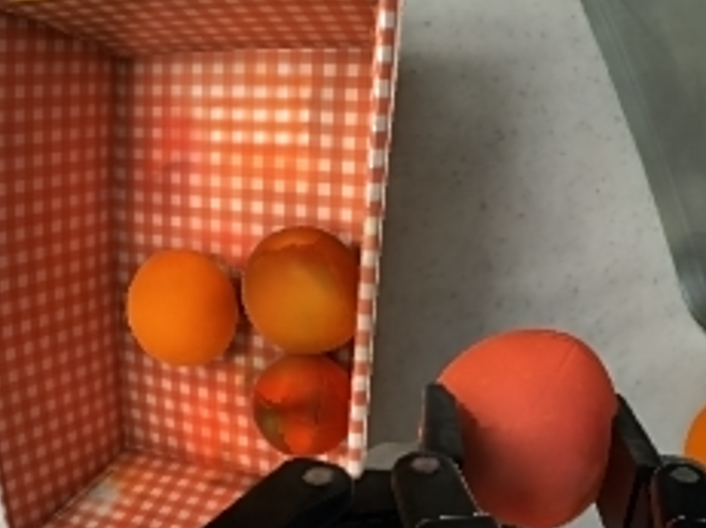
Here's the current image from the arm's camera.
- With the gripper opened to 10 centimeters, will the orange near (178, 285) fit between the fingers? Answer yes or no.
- yes
